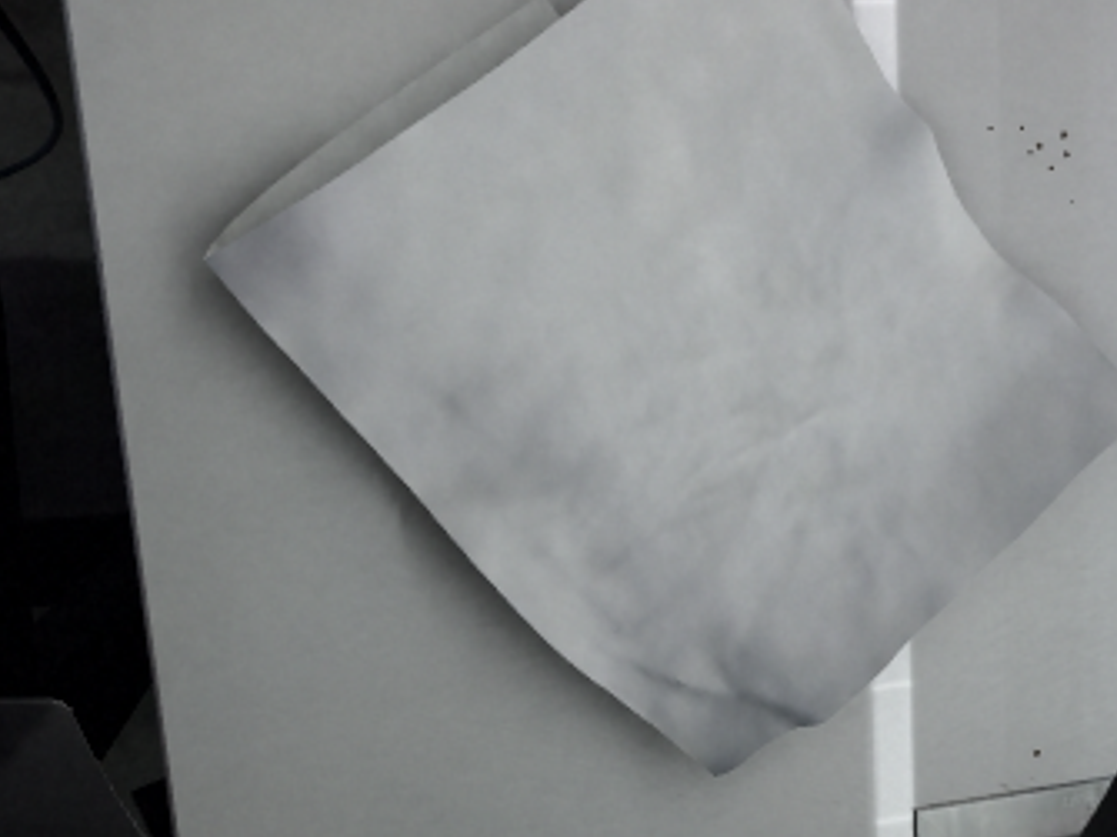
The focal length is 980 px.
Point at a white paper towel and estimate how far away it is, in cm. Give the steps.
Location: (601, 355)
Opposite edges: (470, 43), (949, 603)
Size in the image = √((949 − 470)² + (603 − 43)²) = 737 px
True size ≈ 18.3 cm
Distance from the camera = focal length × true size / size in the image = 980 × 18.3 / 737 = 24.3 cm
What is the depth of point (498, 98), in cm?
21.8
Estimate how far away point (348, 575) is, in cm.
25.0
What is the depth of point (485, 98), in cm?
21.7
